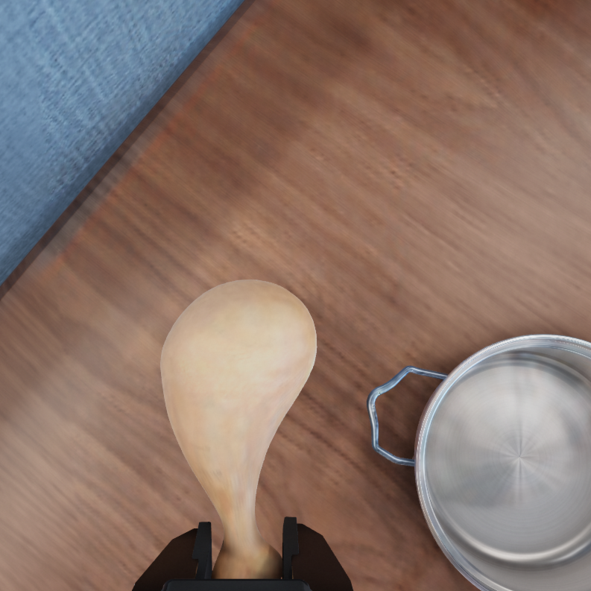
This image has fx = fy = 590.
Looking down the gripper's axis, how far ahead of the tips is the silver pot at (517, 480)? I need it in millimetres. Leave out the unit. 63
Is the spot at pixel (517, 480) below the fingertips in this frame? no
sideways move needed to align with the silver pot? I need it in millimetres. right by 108
